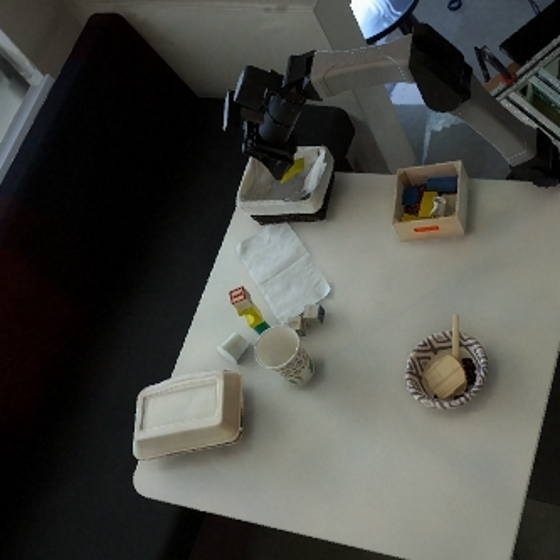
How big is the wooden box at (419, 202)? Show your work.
Real size ≈ 14.4 cm
Edge pixels: (393, 205), (467, 197)
Size in the image = sqrt((467 - 393)^2 + (205 - 197)^2) = 74 px
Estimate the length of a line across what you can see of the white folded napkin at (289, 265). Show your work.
Real size ≈ 12.3 cm
Edge pixels: (257, 285), (308, 254)
Size in the image = sqrt((308 - 257)^2 + (285 - 254)^2) = 60 px
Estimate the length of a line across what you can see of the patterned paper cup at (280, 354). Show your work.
Real size ≈ 12.3 cm
Edge pixels: (267, 329), (297, 384)
Size in the image = sqrt((297 - 267)^2 + (384 - 329)^2) = 63 px
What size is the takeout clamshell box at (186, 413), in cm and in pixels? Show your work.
Real size ≈ 21.7 cm
Edge pixels: (134, 423), (243, 403)
Size in the image = sqrt((243 - 134)^2 + (423 - 403)^2) = 111 px
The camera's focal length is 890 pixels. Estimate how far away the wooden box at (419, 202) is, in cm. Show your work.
Depth = focal length * real size / size in the image = 890 * 14.4 / 74 = 173.2 cm
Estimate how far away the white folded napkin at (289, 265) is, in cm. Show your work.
Depth = focal length * real size / size in the image = 890 * 12.3 / 60 = 182.4 cm
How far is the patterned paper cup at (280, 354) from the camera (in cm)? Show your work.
Depth = focal length * real size / size in the image = 890 * 12.3 / 63 = 173.8 cm
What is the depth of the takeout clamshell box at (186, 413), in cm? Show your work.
Depth = focal length * real size / size in the image = 890 * 21.7 / 111 = 174.0 cm
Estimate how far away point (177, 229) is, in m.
2.32
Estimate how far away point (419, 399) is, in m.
1.57
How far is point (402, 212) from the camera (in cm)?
177.6
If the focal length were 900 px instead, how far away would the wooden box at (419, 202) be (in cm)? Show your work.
Depth = focal length * real size / size in the image = 900 * 14.4 / 74 = 175.1 cm
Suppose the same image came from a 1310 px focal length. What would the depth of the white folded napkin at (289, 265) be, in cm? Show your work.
Depth = focal length * real size / size in the image = 1310 * 12.3 / 60 = 268.6 cm
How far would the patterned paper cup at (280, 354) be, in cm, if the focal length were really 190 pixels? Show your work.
Depth = focal length * real size / size in the image = 190 * 12.3 / 63 = 37.1 cm
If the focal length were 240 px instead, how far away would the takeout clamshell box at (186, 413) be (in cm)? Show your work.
Depth = focal length * real size / size in the image = 240 * 21.7 / 111 = 46.9 cm
